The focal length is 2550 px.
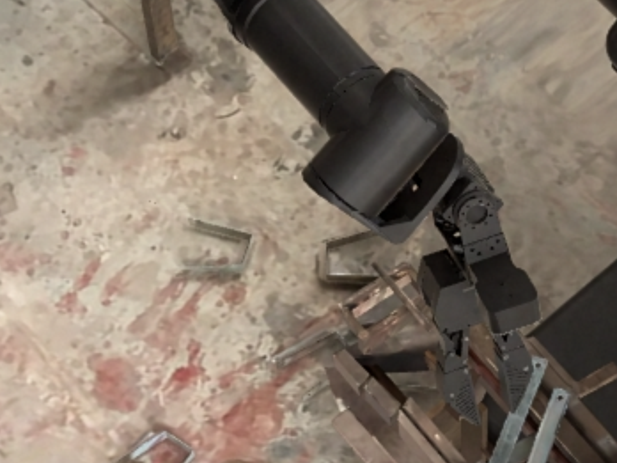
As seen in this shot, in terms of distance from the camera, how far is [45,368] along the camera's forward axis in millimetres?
3451

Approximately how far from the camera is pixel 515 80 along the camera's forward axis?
360.8cm

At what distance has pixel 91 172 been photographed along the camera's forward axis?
11.789ft

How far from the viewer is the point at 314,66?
2.258 m

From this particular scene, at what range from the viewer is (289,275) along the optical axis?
11.443 ft

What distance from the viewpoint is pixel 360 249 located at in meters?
3.499

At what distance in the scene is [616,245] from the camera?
11.379 feet

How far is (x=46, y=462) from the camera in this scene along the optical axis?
338.3 centimetres

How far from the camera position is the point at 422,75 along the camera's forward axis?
11.893 ft
